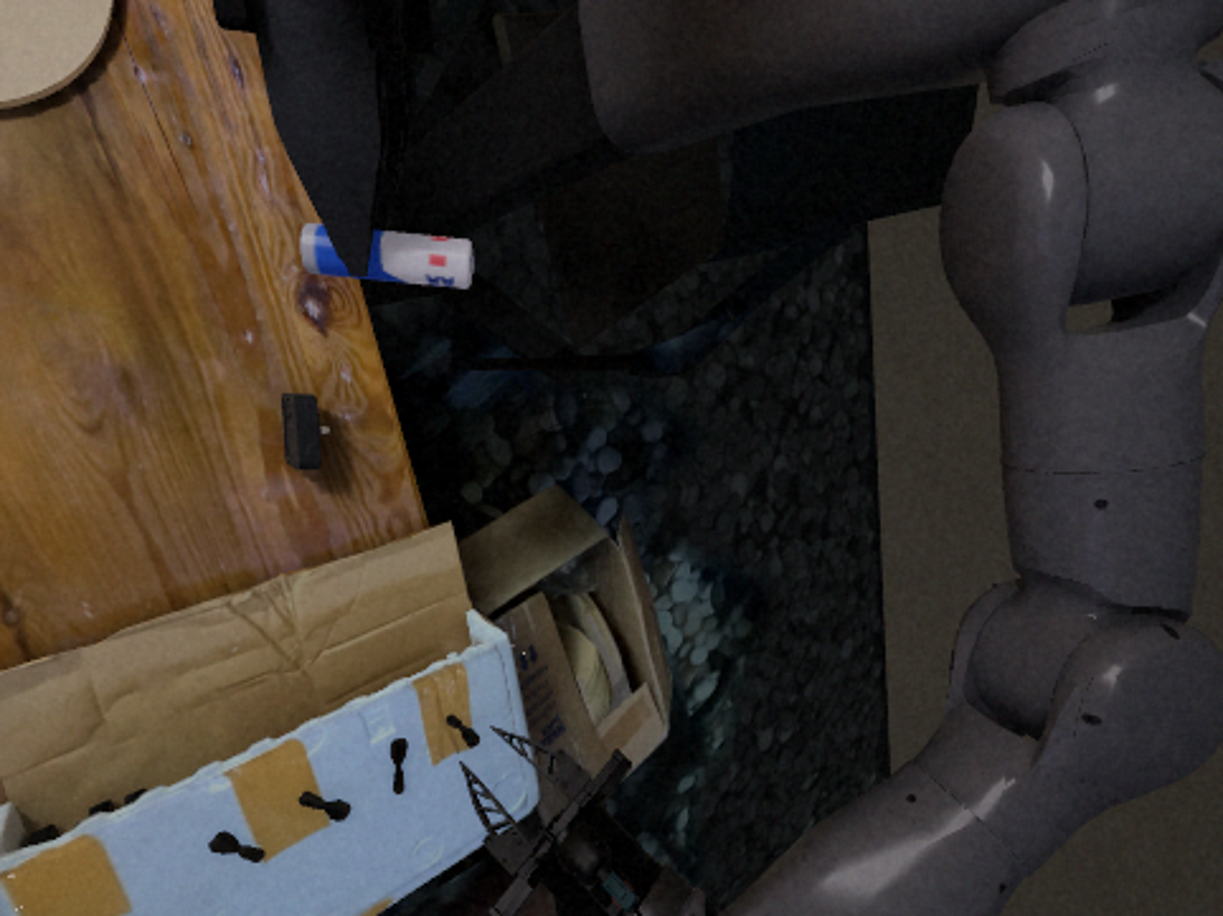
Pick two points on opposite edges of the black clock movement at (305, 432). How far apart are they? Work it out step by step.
True size ≈ 5.6 cm
Edge pixels: (305, 393), (305, 469)
Apparent size = 469 - 393 = 76 px
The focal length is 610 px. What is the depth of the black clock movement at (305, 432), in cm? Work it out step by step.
Depth = focal length · true size / apparent size = 610 · 5.6 / 76 = 44.9 cm
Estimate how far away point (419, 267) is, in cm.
18.3
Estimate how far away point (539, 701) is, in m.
0.838
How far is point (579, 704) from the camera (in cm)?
88.2
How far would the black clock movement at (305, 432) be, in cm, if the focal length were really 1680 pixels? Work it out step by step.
Depth = focal length · true size / apparent size = 1680 · 5.6 / 76 = 123.8 cm
